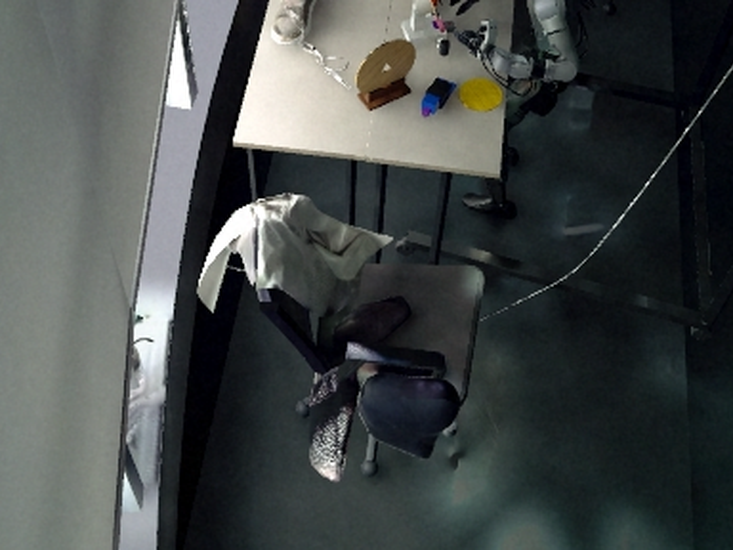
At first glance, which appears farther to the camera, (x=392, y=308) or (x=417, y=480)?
(x=417, y=480)

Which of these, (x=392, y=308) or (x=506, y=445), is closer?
(x=392, y=308)

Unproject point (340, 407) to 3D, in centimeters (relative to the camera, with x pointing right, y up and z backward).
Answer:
(-7.1, -36.3, -290.5)

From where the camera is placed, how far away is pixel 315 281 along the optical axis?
2.968 meters

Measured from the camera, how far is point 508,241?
3.867 metres

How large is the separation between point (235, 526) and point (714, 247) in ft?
6.542

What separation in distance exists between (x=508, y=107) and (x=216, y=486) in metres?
1.519

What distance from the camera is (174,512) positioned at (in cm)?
320.8

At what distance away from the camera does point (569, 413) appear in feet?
11.471

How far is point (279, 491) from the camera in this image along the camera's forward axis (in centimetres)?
332.1

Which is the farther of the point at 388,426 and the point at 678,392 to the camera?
the point at 678,392

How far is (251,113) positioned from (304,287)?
0.593 meters

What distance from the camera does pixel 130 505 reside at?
2789 mm

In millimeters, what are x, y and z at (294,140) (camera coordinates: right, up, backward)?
(-209, 393, -3102)

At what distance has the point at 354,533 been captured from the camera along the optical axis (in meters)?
3.254

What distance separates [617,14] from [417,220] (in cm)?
142.1

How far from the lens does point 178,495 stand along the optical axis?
3.307 metres
